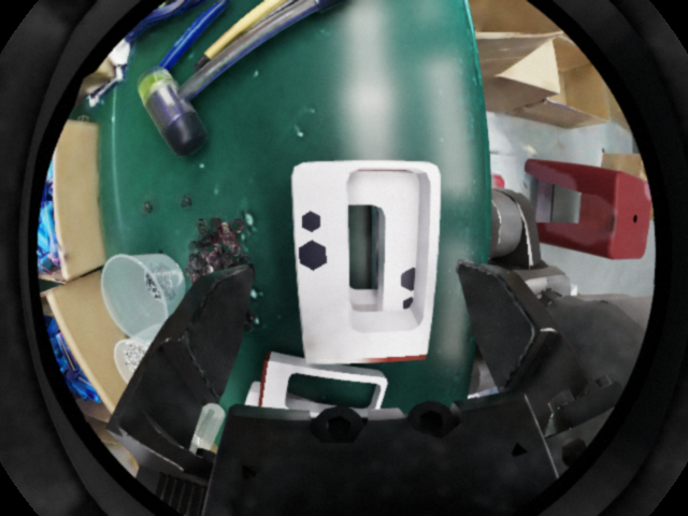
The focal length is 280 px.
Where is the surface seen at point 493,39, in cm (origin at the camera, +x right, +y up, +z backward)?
(22.6, 33.0, -27.9)

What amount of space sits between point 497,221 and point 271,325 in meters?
0.27

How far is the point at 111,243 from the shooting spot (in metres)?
0.20

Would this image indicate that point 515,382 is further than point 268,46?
No

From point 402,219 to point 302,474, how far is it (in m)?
0.13

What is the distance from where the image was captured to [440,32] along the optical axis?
0.500 ft

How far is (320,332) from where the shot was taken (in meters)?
0.13

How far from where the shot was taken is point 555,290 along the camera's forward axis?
26.5 cm

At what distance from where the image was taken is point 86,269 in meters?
0.17

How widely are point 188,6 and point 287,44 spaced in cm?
10.7

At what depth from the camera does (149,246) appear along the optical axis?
197 millimetres

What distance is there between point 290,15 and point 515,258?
0.35 m

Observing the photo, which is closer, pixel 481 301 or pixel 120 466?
pixel 120 466

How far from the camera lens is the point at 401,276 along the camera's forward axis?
5.73 inches

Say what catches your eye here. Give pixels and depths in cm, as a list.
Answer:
- black handled mallet [186, 129]: 14.7 cm

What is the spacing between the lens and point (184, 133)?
0.15 metres

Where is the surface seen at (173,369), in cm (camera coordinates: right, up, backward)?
(-4.3, -2.8, -5.6)

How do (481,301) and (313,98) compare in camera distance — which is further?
(313,98)
